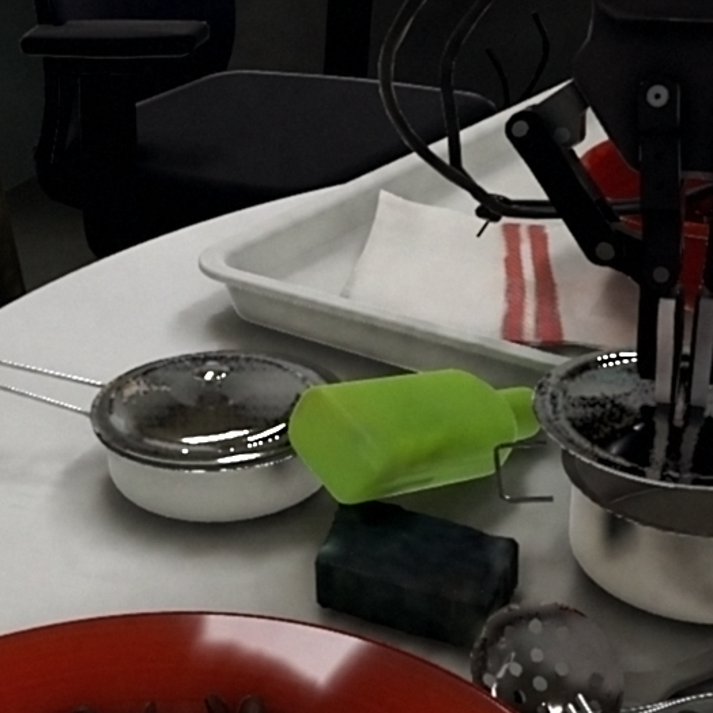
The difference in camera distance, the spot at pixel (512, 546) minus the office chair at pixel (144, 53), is -1.149 m.
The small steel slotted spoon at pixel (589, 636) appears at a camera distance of 0.443 m.
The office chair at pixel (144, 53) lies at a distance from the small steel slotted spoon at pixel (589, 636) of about 1.310 m.
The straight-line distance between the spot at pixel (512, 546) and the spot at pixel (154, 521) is 0.138 m.
